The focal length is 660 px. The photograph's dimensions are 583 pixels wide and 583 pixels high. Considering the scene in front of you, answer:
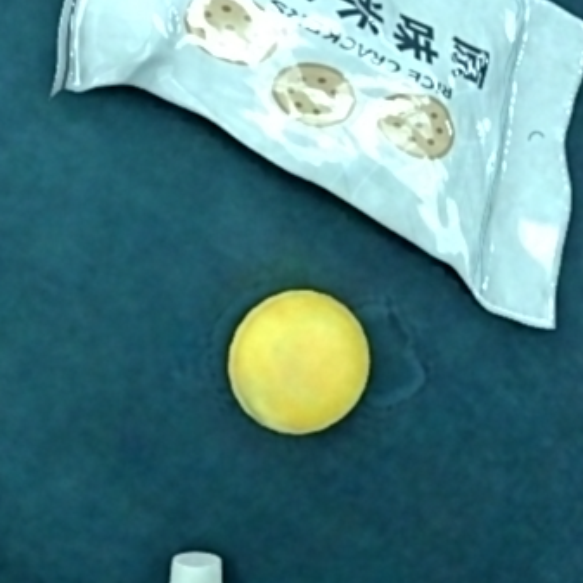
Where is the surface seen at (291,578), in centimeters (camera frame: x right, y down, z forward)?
(0.4, 10.2, 22.2)

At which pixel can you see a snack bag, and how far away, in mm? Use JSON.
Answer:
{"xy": [461, 109], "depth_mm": 209}

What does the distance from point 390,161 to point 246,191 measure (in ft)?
0.161

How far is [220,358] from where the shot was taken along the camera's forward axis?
21.6cm

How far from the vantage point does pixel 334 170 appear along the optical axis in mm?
204

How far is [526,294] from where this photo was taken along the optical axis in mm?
234

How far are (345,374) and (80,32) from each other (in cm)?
13.9

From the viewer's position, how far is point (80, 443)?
20.6 cm

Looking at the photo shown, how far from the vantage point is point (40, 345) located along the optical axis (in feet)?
0.666

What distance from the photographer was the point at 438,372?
23.4cm

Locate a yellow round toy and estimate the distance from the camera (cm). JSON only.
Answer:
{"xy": [300, 341], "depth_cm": 20.1}

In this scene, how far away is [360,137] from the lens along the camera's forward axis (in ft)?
0.662

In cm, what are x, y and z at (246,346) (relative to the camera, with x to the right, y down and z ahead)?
(-1.4, 1.7, 20.5)

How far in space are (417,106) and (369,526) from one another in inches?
5.65

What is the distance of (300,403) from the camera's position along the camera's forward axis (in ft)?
0.661
